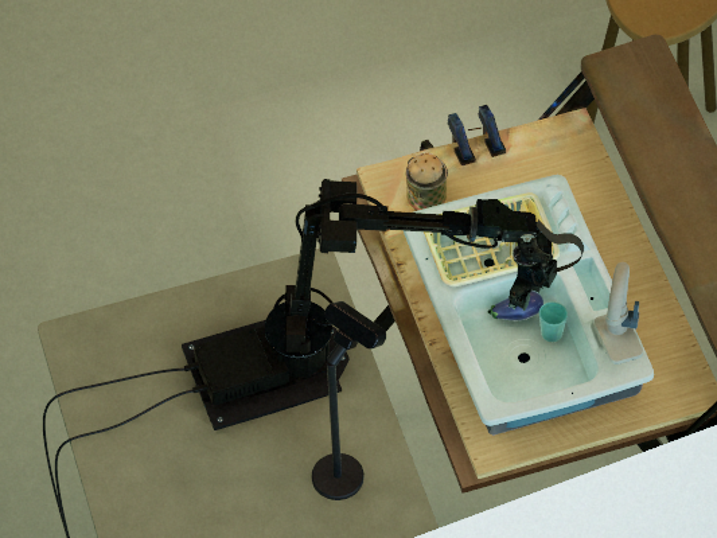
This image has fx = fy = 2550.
Looking at this photo, what's the depth of the yellow dish rack located at 449,279?
Options: 1.8 metres | 2.6 metres | 5.6 metres | 3.8 metres
=> 3.8 metres
What's the depth to the faucet spout located at 614,319?
Options: 3.6 metres | 1.6 metres
=> 3.6 metres
Camera distance of the teal cup located at 549,316?
Options: 3.8 metres | 6.5 metres
=> 3.8 metres
